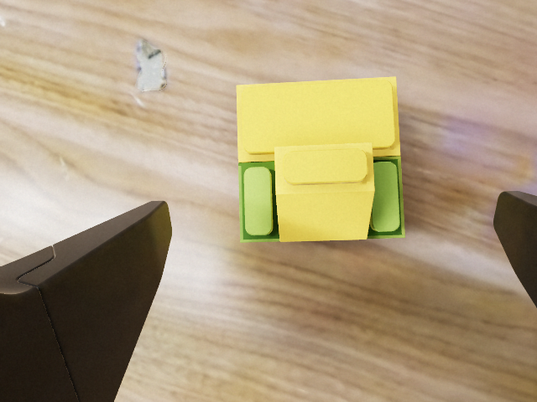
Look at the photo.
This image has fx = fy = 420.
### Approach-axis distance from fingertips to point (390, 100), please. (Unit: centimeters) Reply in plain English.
Ignoring sideways offset, point (390, 100) is ahead of the fingertips along the gripper's axis by 6.3 cm.

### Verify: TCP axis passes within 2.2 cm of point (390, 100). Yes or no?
no

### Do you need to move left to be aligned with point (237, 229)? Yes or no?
yes

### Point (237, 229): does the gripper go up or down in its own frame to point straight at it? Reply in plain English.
To aim directly at point (237, 229), the end effector must shift, in its own frame, down.

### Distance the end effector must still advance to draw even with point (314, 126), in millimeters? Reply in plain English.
In the gripper's forward direction, the gap from the tips to point (314, 126) measures 59 mm.

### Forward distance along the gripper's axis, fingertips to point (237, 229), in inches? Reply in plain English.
Point (237, 229) lies ahead of the gripper tips, along the gripper axis, by 3.4 in.

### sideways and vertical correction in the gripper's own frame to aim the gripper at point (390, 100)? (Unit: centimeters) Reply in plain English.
The sideways and vertical offset from the gripper's axis to point (390, 100) is 2.8 cm to the right and 1.7 cm up.

